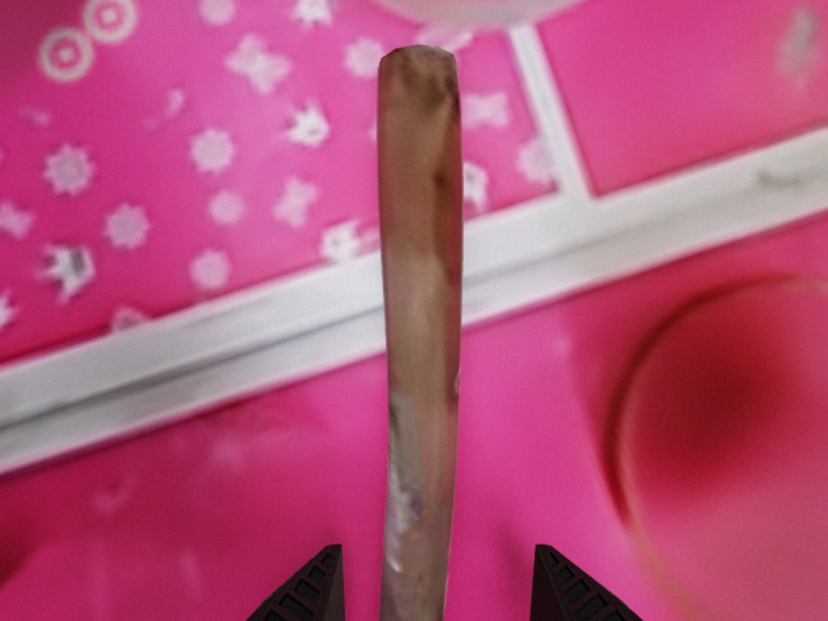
Which way is the surface at column 389, row 530 from the fingertips, left or right, and how far? Answer: 0.6 in left.
gripper to the surface at column 400, row 579: go left or go right? Answer: Left.
To center the surface at column 442, row 594 on the gripper's axis, what sideways and vertical motion is required? Answer: 0.1 in right; 0.7 in down.
Find the depth of the surface at column 442, row 594. Answer: 5.0 in.
How far above or below the gripper's pointing line does the surface at column 400, row 579 sit in the in-hand camera? Answer: 0.5 in down.
